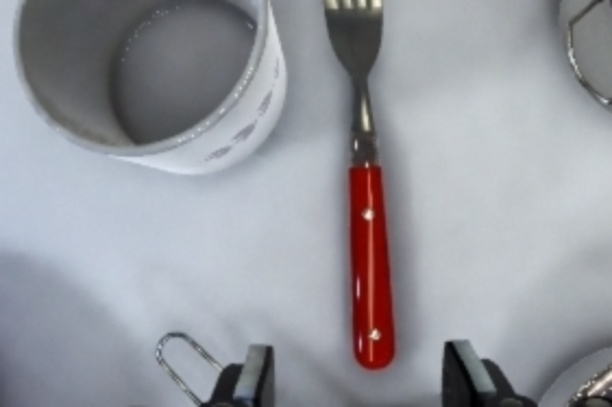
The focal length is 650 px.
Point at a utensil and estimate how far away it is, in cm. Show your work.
Position in the image: (364, 194)
Endpoints: (353, 8), (367, 369)
Apparent span = √((367 − 353)² + (369 − 8)²) = 361 px
True span ≈ 15.5 cm
Distance from the camera = focal length × true span ÷ apparent span = 650 × 15.5 ÷ 361 = 27.9 cm
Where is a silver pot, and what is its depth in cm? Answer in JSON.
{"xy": [589, 25], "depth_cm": 24.8}
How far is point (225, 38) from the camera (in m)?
0.28
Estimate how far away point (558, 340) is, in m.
0.27
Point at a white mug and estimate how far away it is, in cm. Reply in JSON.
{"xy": [142, 31], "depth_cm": 27.7}
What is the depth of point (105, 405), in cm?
26.3
